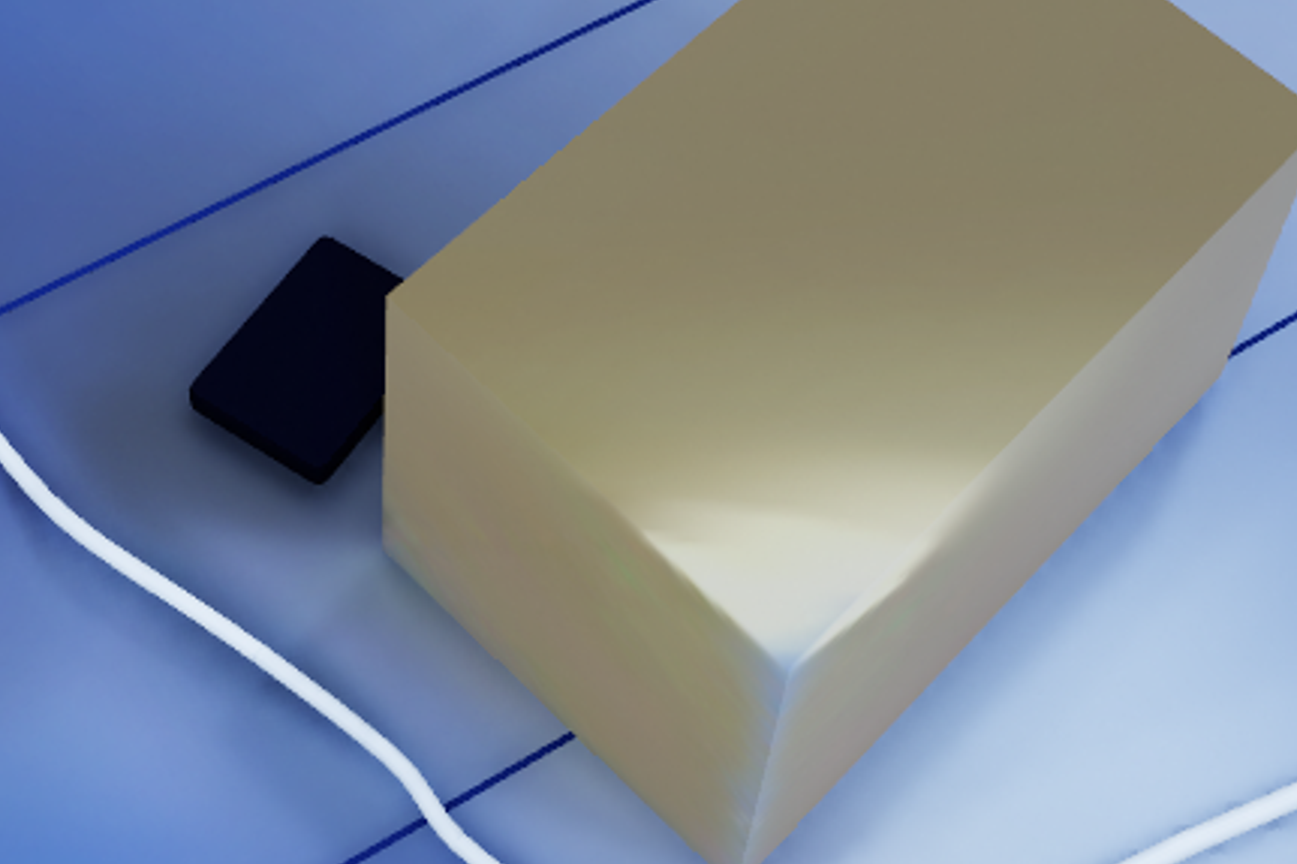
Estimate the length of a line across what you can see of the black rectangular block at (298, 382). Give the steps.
Physical size ≈ 7.0 cm
Edges: (249, 445), (388, 271)
Size in pixels = √((388 − 249)² + (445 − 271)²) = 223 px
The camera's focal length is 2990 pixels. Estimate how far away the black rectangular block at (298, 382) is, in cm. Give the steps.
Distance = focal length × physical size / size in pixels = 2990 × 7.0 / 223 = 93.9 cm
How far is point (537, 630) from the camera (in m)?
0.806
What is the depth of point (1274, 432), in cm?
90.0
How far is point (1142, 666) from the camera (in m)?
0.848
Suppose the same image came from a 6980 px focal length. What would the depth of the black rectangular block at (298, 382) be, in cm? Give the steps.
Distance = focal length × physical size / size in pixels = 6980 × 7.0 / 223 = 219.1 cm
